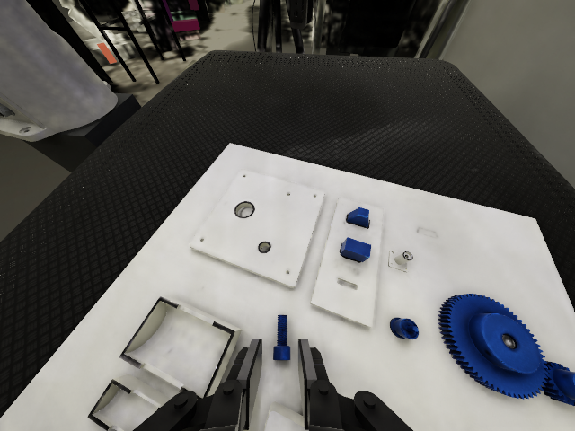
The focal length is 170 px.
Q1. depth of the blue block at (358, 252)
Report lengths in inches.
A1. 5.7 inches

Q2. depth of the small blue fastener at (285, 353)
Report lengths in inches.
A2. 4.8 inches

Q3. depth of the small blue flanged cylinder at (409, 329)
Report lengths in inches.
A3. 4.9 inches

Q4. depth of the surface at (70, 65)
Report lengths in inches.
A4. 10.5 inches

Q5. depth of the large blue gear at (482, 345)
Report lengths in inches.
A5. 4.7 inches

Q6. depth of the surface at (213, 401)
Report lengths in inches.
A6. 2.9 inches

